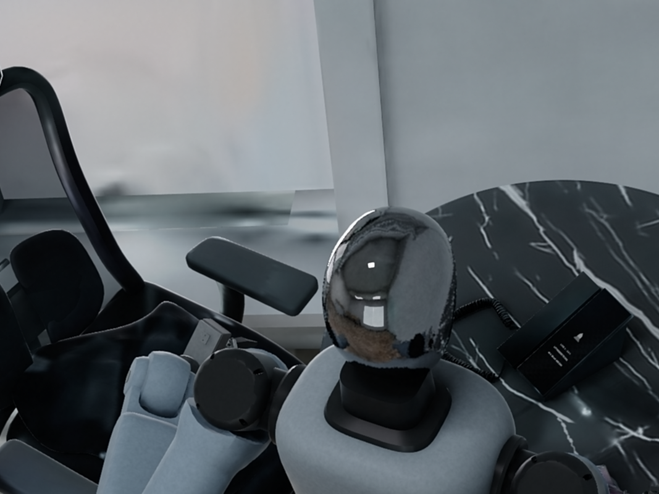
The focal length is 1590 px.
1. is the black desk phone near x=559, y=372 more distant from the lens than point x=343, y=411
Yes.
2. is point x=569, y=451 more distant from the lens than point x=493, y=147
No.
3. Report the depth value at the black phone cord near x=485, y=304. In metres, please. Leave out the unit.
2.67
4. Find the distance between point x=343, y=411 and the black desk phone near x=559, y=372. In metres, please. Leave out the unit.
0.78
5. Estimate the real-world distance between point x=569, y=451 and the black phone cord near x=485, y=304. In metres, please. Leave out the unit.
0.32
6. Along the viewing direction, how far away is point x=618, y=371 in metres? Leave out the unit.
2.56
7. How far into the scene is point x=8, y=73, counting from the camera in metres? Leave out the unit.
2.79
